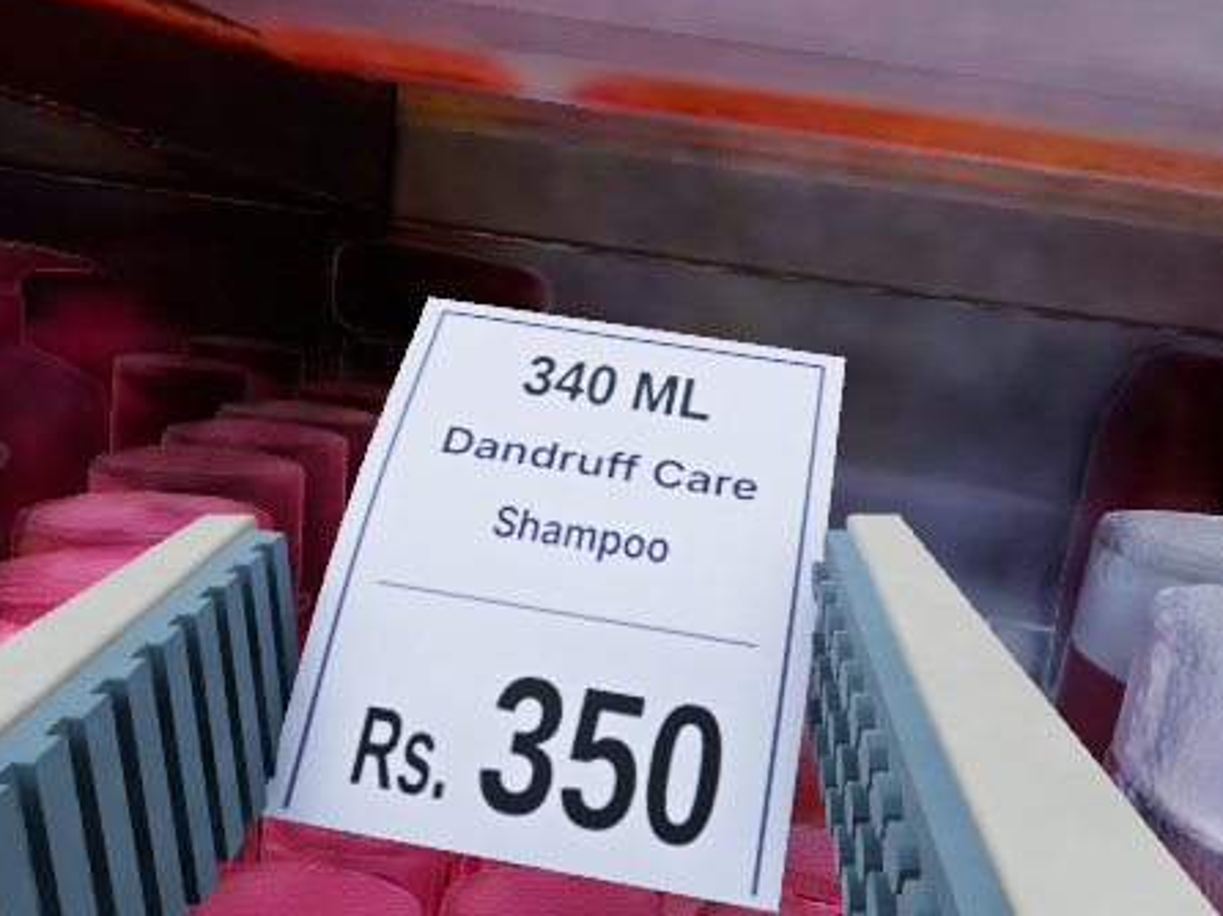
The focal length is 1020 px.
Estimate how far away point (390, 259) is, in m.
0.510
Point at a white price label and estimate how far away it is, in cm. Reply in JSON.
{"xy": [563, 659], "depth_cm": 8.1}
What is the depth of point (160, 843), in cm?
6.2
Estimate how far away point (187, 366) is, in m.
0.407
